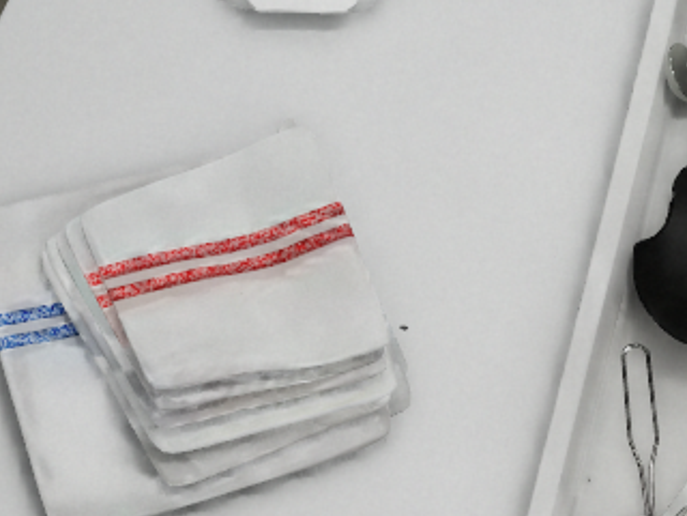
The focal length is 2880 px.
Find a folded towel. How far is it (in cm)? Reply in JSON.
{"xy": [205, 357], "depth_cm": 156.5}
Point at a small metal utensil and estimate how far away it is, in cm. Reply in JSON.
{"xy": [679, 69], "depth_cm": 167.5}
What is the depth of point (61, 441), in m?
1.60
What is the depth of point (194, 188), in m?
1.63
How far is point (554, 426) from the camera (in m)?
1.58
